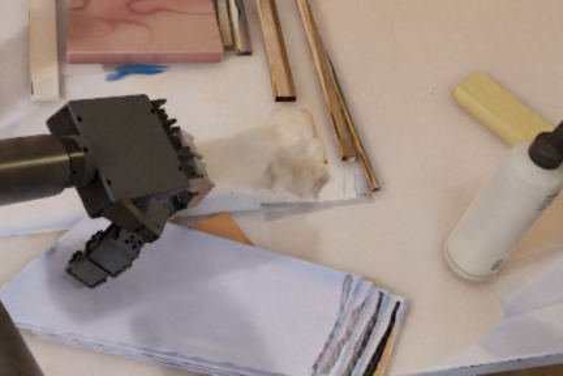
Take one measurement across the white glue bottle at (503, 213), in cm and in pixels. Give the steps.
Physical size ~ 6.0 cm
Endpoints: (477, 194), (527, 232)
Size in pixels = sqrt((527 - 477)**2 + (232 - 194)**2) = 63 px
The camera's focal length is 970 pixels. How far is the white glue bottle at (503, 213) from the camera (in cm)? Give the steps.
Depth = focal length * physical size / size in pixels = 970 * 6.0 / 63 = 92.4 cm
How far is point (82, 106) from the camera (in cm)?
80.9
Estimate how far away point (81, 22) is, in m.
1.096
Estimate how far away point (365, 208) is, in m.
1.061
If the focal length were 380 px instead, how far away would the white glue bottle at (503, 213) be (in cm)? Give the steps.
Depth = focal length * physical size / size in pixels = 380 * 6.0 / 63 = 36.2 cm
